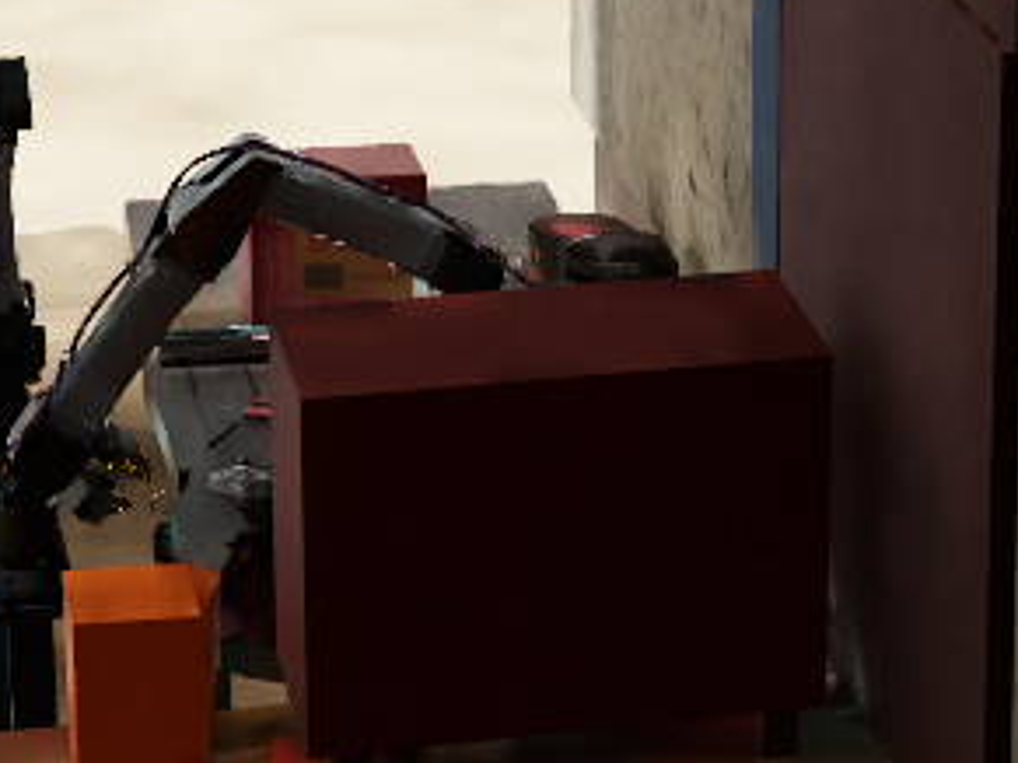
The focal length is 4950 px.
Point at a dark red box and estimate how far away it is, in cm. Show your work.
Position in the image: (449, 516)
Opposite edges: (273, 554), (828, 510)
Apparent size = √((828 − 273)² + (554 − 510)²) = 557 px
Physical size ≈ 44.6 cm
Distance from the camera = focal length × physical size / apparent size = 4950 × 44.6 / 557 = 396.4 cm
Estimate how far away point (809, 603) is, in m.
3.951
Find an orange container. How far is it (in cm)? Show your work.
Position in the image: (124, 705)
Opposite edges: (66, 684), (212, 684)
Apparent size = 212 − 66 = 146 px
Physical size ≈ 11.5 cm
Distance from the camera = focal length × physical size / apparent size = 4950 × 11.5 / 146 = 389.9 cm
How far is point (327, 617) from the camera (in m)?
3.854
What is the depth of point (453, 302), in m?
4.014
